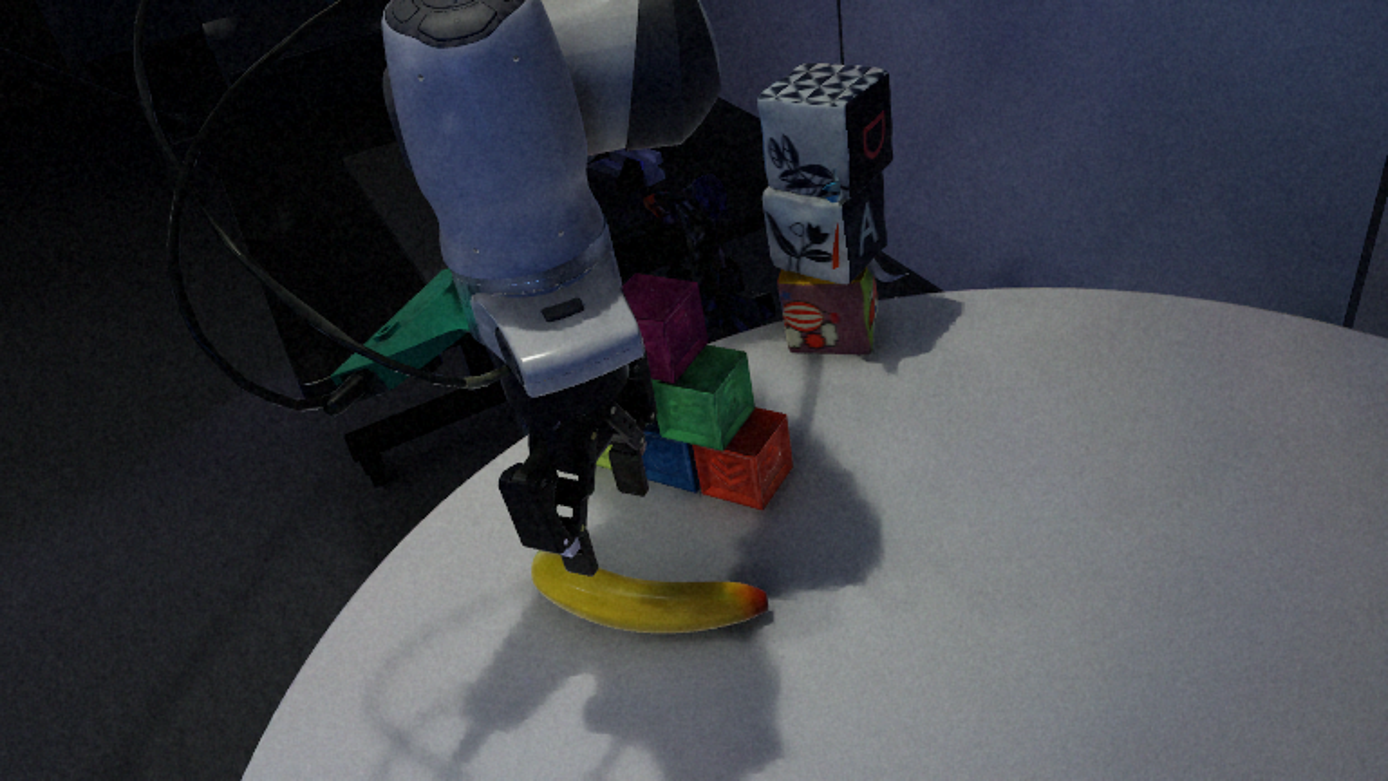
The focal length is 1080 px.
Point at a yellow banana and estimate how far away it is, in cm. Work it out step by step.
Pixel: (673, 604)
Opposite edges: (533, 582), (753, 618)
Size in the image = sqrt((753 - 533)**2 + (618 - 582)**2) = 223 px
Physical size ~ 15.6 cm
Depth = focal length * physical size / size in the image = 1080 * 15.6 / 223 = 75.6 cm
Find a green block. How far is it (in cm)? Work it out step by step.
Pixel: (693, 420)
Opposite edges: (698, 354), (710, 448)
Size in the image = sqrt((710 - 698)**2 + (448 - 354)**2) = 95 px
Physical size ~ 7.1 cm
Depth = focal length * physical size / size in the image = 1080 * 7.1 / 95 = 80.7 cm
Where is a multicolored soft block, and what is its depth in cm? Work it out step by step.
Pixel: (828, 313)
Opposite edges: (782, 312), (878, 310)
Size in the image = sqrt((878 - 782)**2 + (312 - 310)**2) = 96 px
Physical size ~ 8.4 cm
Depth = focal length * physical size / size in the image = 1080 * 8.4 / 96 = 94.5 cm
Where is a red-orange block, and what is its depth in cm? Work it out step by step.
Pixel: (758, 478)
Opposite edges: (695, 466), (791, 454)
Size in the image = sqrt((791 - 695)**2 + (466 - 454)**2) = 97 px
Physical size ~ 7.7 cm
Depth = focal length * physical size / size in the image = 1080 * 7.7 / 97 = 85.7 cm
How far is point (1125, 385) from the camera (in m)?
0.87
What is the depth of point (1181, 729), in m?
0.62
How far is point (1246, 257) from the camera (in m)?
1.58
